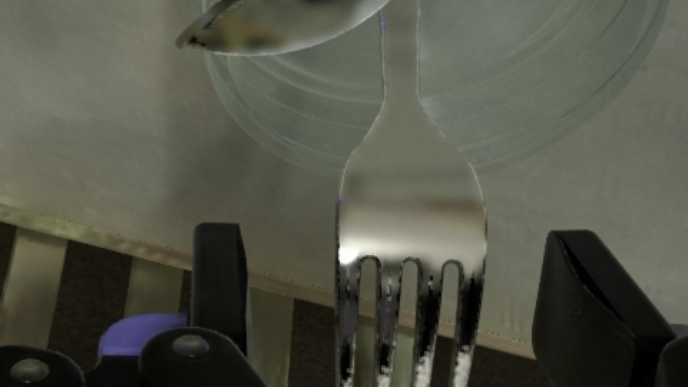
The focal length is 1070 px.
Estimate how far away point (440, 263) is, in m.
0.173
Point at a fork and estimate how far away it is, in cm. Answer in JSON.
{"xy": [399, 204], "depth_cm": 17.5}
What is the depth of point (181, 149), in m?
0.371
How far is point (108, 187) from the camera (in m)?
0.387
